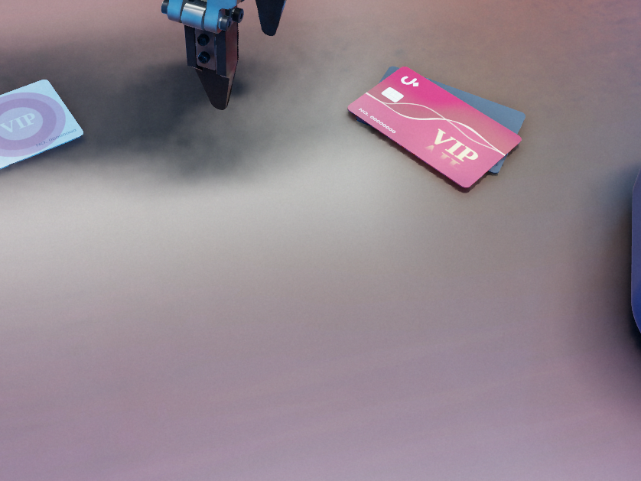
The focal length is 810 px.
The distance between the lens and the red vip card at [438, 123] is 0.456m.
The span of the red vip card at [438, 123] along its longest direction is 0.085m.
